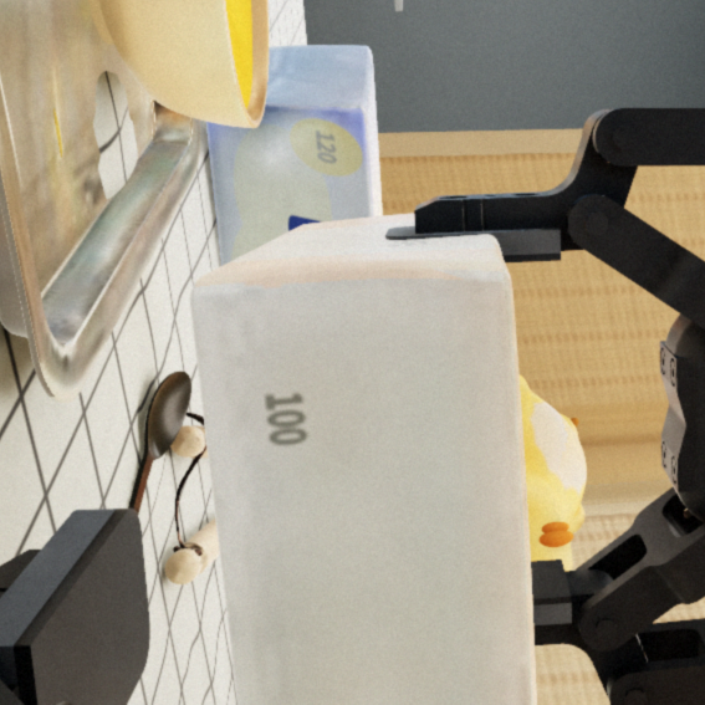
**Please report the distance between the fingertips and the black spoon near (161, 419).**
37.5 cm

**Camera view: the silver metal tray near (59, 258) left or right of the gripper?**
Left

**Looking at the image, how far left or right of the fingertips is point (515, 435)?**
0.8 cm to the right

**What's the approach distance from the fingertips to the silver metal tray near (59, 258)?**
24.2 cm

